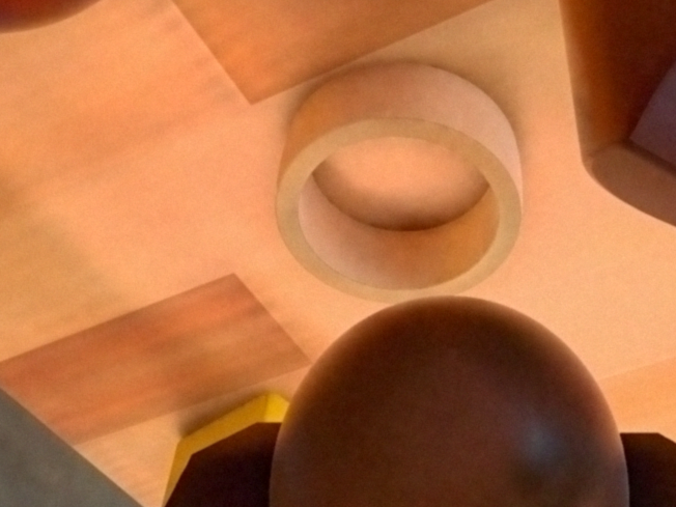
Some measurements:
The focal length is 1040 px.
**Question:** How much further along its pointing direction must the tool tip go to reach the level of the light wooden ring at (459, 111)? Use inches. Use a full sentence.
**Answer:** The gripper's remaining advance to be level with the light wooden ring at (459, 111) is 2.1 in.

